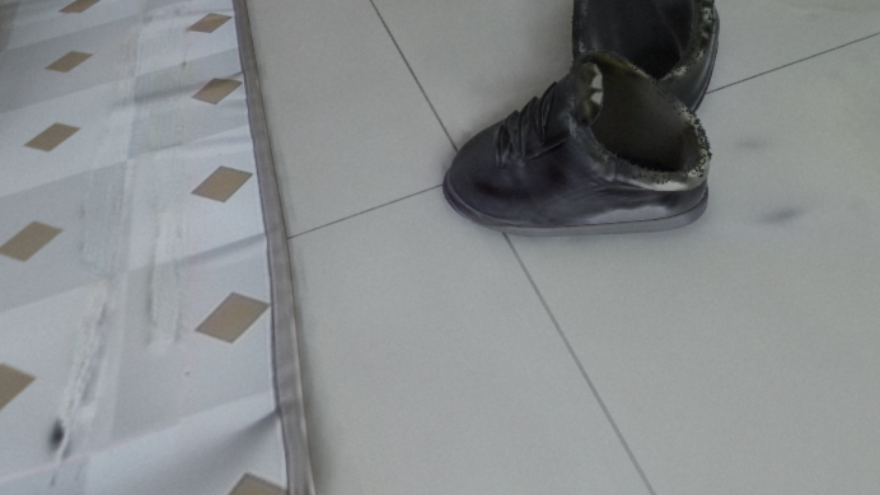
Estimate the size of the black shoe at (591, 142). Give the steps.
Real size ≈ 19.8 cm
Endpoints: (467, 142), (710, 142)
Size in the image = 710 − 467 = 243 px
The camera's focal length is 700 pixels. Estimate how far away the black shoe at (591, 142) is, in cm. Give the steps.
Depth = focal length × real size ÷ size in the image = 700 × 19.8 ÷ 243 = 57.0 cm
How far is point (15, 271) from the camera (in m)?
0.624
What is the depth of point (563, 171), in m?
0.533
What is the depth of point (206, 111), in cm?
76.5
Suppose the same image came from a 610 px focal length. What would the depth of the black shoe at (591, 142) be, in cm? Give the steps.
Depth = focal length × real size ÷ size in the image = 610 × 19.8 ÷ 243 = 49.7 cm
